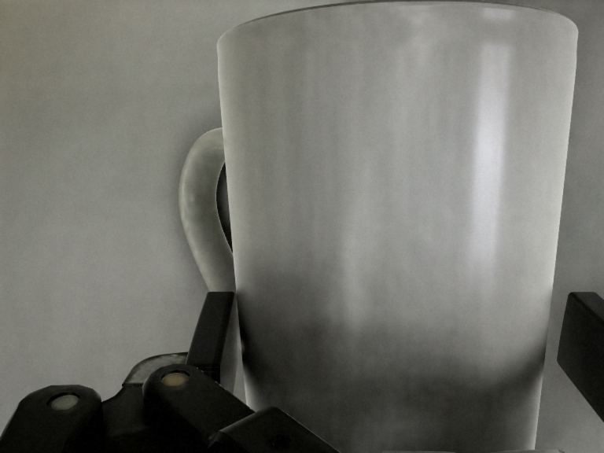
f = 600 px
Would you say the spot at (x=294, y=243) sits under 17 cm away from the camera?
yes
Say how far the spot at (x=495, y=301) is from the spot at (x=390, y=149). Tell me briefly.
3.7 cm or so.
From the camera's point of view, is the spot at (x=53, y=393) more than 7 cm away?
yes
